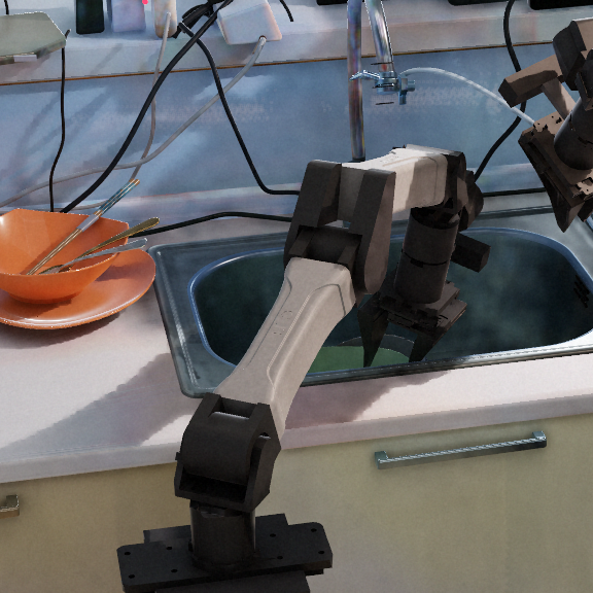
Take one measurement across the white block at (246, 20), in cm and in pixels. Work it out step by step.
True size ≈ 7.0 cm
Opposite edges: (218, 23), (274, 19)
Size in pixels = √((274 - 218)² + (23 - 19)²) = 56 px
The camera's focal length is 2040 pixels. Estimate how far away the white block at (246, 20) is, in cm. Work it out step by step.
Depth = focal length · true size / size in pixels = 2040 · 7.0 / 56 = 255.0 cm
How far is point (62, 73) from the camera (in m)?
2.520
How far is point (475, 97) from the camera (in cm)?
268.2
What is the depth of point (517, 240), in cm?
261.3
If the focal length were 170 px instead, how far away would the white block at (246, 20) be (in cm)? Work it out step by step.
Depth = focal length · true size / size in pixels = 170 · 7.0 / 56 = 21.2 cm
